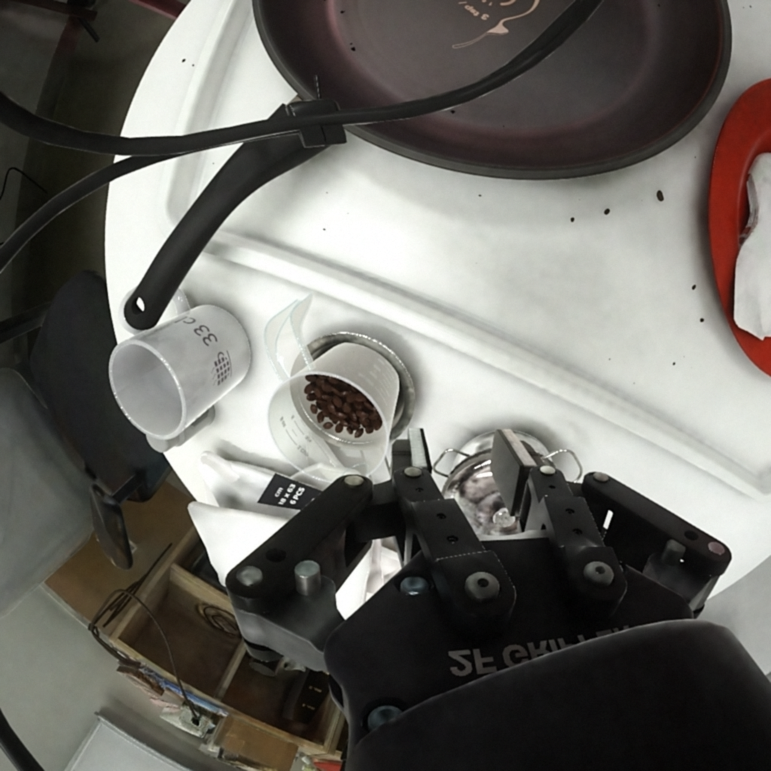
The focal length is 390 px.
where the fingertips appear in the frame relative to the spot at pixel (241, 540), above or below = Above.
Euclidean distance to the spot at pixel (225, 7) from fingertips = 13.8 in.
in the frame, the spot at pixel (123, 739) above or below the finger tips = Below.
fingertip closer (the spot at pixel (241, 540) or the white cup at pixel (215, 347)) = The white cup at pixel (215, 347).
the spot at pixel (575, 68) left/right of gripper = Right.
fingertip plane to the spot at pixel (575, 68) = 3.3 in.
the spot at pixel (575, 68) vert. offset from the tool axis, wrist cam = Up 8.9 in.
